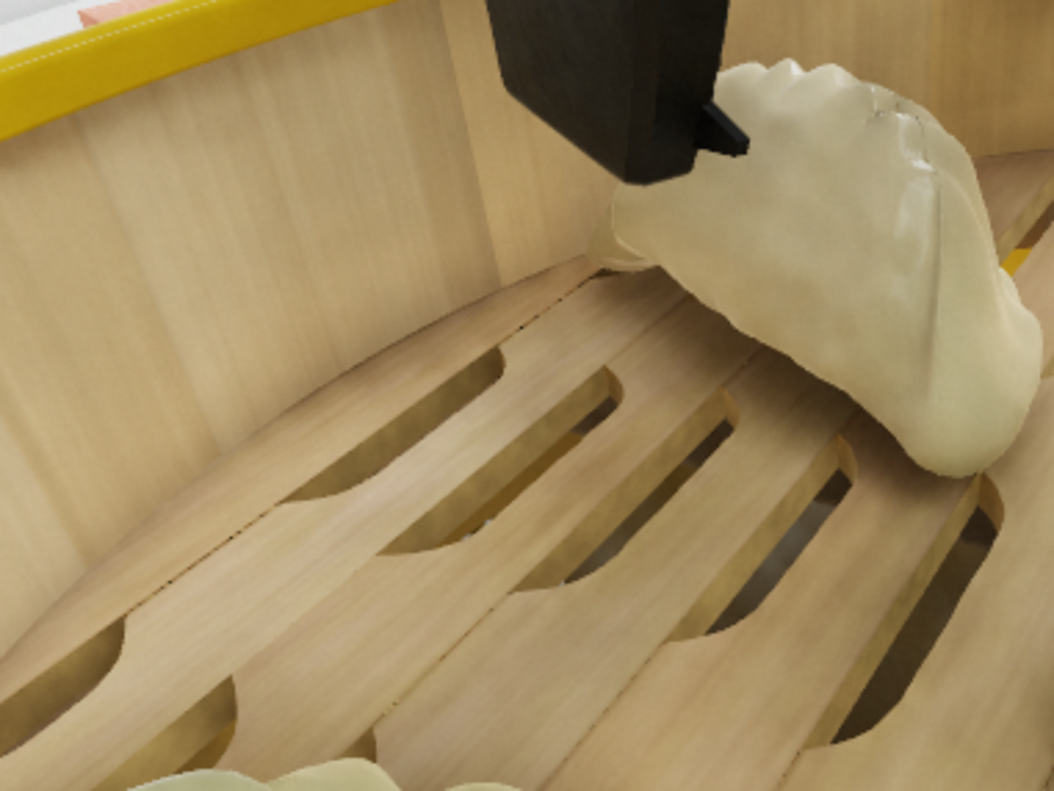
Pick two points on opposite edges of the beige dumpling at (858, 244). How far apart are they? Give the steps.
Actual size ≈ 2.4 cm
Edges: (789, 356), (936, 119)
Apparent size = √((936 - 789)² + (356 - 119)²) = 279 px
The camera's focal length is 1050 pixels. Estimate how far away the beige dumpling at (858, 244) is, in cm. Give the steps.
Depth = focal length · actual size / apparent size = 1050 · 2.4 / 279 = 9.0 cm
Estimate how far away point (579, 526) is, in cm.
9.1
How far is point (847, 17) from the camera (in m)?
0.135
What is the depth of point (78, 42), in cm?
8.5
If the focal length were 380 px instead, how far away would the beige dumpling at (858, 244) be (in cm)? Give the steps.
Depth = focal length · actual size / apparent size = 380 · 2.4 / 279 = 3.3 cm
